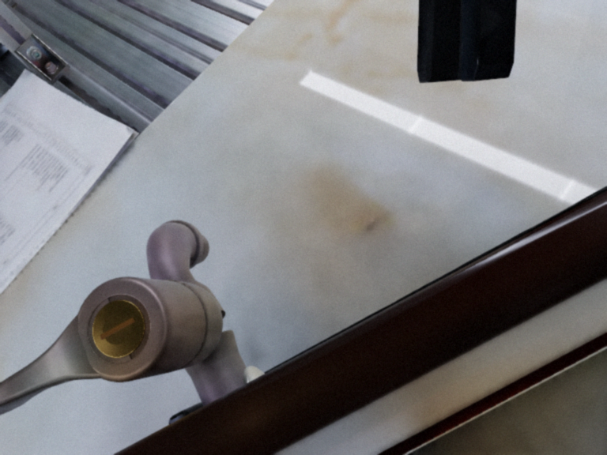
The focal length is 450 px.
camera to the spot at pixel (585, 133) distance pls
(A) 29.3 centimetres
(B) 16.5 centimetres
A
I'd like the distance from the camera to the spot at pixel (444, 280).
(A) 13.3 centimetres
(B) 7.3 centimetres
B
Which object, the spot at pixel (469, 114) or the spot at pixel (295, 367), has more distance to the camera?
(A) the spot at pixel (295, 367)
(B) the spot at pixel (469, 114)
B
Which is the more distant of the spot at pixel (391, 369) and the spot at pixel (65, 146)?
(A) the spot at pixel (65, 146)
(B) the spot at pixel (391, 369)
A
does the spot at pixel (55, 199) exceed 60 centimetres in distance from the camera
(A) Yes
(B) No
B
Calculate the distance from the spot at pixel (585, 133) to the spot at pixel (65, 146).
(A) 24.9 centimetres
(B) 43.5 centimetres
B
